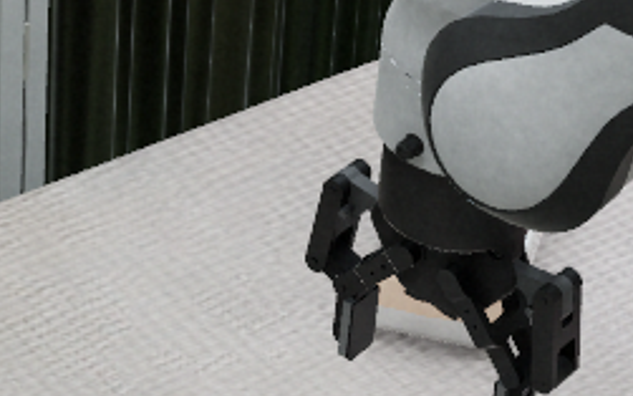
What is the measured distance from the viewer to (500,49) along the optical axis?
4.433ft

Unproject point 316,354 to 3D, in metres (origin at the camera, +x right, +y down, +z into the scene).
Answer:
(0.000, 0.086, 1.830)

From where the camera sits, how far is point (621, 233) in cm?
194.4

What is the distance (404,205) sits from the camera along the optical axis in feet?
5.061

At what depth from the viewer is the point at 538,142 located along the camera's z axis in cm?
134.9

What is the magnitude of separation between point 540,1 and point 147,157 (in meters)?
0.632

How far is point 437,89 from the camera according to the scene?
137.3cm

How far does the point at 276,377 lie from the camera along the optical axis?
5.940 feet

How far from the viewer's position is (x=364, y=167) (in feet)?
5.297

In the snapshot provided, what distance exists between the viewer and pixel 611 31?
131.8 centimetres

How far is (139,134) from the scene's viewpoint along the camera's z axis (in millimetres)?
2431

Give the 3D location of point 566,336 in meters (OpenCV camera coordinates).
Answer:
(0.118, 0.066, 1.568)

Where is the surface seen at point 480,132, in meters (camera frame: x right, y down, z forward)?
(0.067, -0.027, 1.359)
